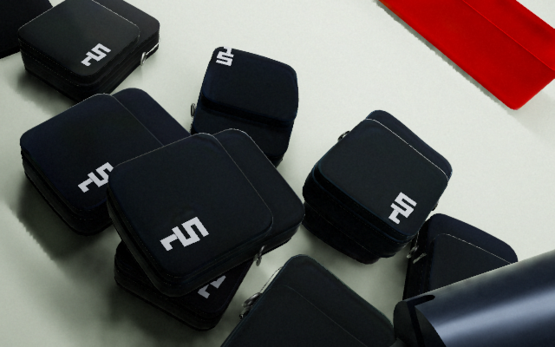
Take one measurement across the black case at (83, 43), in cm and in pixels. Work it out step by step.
Physical span ~ 18.3 cm
Edge pixels: (41, 81), (130, 3)
Span in pixels = sqrt((130 - 41)**2 + (81 - 3)**2) = 118 px
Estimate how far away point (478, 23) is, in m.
0.865
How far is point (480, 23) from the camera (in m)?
0.861
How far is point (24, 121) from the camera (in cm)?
60.9
